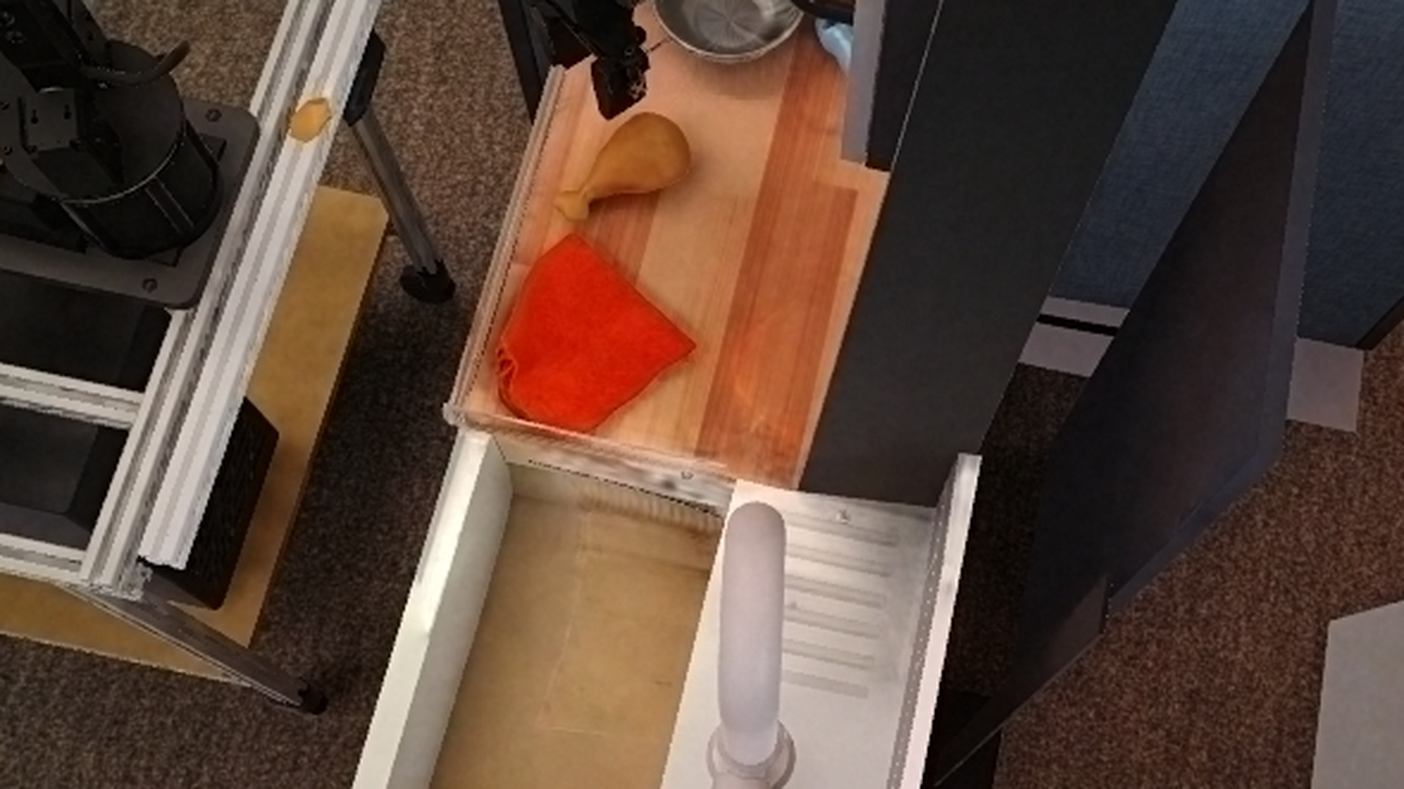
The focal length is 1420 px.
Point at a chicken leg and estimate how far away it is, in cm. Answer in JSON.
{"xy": [630, 160], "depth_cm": 85.4}
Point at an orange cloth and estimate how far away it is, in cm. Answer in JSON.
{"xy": [597, 339], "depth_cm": 84.2}
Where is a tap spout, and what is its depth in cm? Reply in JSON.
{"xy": [759, 682], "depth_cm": 58.8}
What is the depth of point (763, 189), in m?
0.883
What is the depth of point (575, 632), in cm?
90.8
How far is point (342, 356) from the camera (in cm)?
122.2
